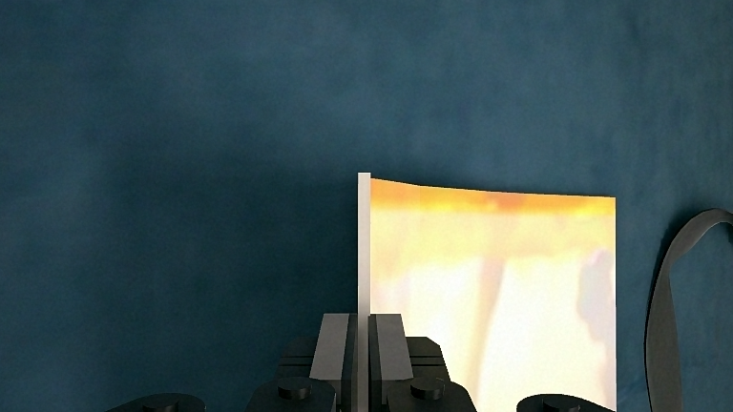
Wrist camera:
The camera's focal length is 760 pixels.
how far is the spot at pixel x=681, y=382 from the spot at pixel x=447, y=251 in real life
197 mm

how far is the spot at pixel x=375, y=319 from the spot at pixel x=668, y=134 in real life
253 mm

how far is the spot at pixel x=357, y=45 from the spot at pixel x=108, y=364 in real life
115 mm

